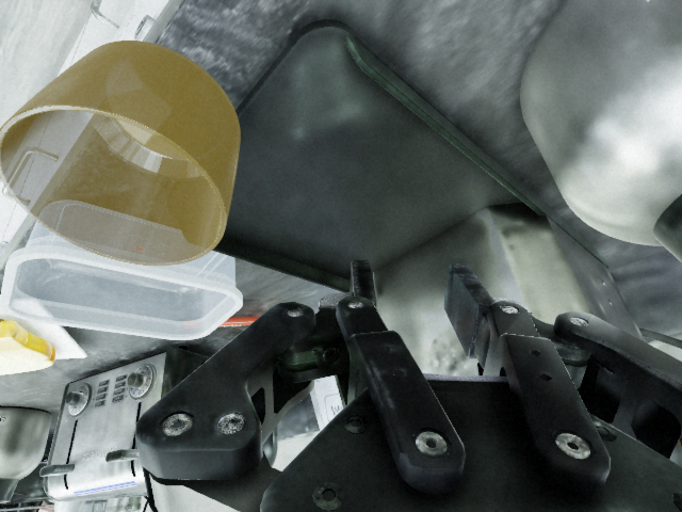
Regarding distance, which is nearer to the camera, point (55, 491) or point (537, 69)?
point (537, 69)

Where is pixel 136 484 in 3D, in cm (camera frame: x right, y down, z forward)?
(-27.8, 31.2, 54.8)

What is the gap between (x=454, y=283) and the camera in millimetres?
159

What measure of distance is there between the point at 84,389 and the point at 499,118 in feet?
2.320

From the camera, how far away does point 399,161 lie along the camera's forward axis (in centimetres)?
31.4

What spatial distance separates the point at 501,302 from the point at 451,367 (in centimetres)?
24.4

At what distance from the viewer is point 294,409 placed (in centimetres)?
89.3

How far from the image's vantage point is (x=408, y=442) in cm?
7.0

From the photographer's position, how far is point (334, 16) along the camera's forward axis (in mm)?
226

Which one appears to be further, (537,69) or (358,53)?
(537,69)

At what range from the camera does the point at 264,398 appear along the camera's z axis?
0.102 metres

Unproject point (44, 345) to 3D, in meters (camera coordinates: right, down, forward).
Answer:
(-0.375, 0.112, 0.508)

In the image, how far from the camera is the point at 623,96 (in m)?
0.192

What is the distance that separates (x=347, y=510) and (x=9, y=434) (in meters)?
1.009

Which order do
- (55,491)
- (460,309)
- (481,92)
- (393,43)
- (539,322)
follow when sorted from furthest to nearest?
(55,491) → (481,92) → (393,43) → (460,309) → (539,322)

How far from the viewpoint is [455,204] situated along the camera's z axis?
370 mm

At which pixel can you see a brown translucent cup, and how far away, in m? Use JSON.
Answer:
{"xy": [147, 160], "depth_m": 0.281}

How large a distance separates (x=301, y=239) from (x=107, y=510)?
0.919 meters
